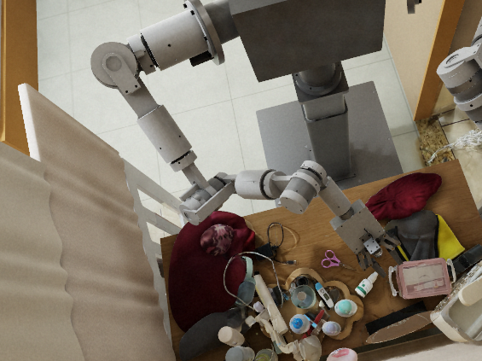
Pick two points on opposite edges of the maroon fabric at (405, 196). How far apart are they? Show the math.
Real size: about 11.1 cm
Endpoints: (396, 179), (415, 212)
Apparent size = sqrt((415 - 396)^2 + (212 - 179)^2) = 38 px
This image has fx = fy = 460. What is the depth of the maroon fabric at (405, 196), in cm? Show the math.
Distance from the camera = focal length * real size / apparent size = 460 * 11.1 / 38 = 134.4 cm
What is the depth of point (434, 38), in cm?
179.2
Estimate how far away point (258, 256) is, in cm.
129.8
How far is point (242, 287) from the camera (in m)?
1.202
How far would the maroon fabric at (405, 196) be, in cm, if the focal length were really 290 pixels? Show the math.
Distance from the camera = focal length * real size / apparent size = 290 * 11.1 / 38 = 84.7 cm
